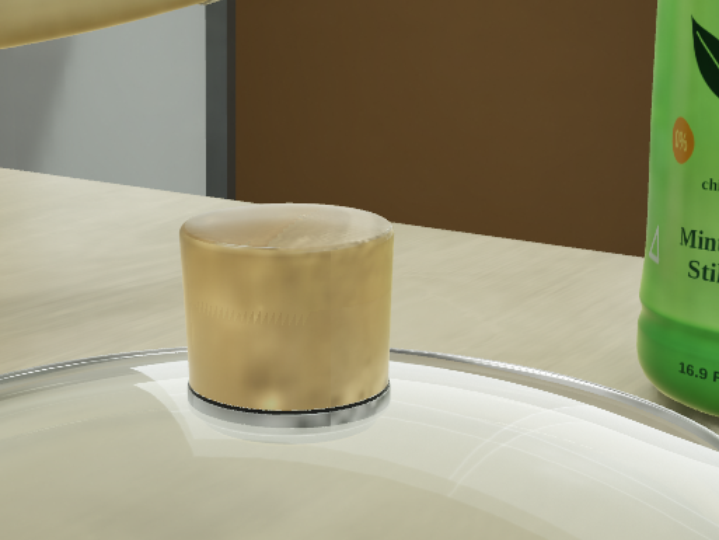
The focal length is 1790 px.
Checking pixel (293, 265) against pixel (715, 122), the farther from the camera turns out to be pixel (715, 122).
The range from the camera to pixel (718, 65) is 14.4 in.
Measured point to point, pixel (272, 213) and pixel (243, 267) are 0.7 in apart.
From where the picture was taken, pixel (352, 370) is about 11.5 in away.
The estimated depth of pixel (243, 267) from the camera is 11.2 in.
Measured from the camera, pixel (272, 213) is 11.8 in away.
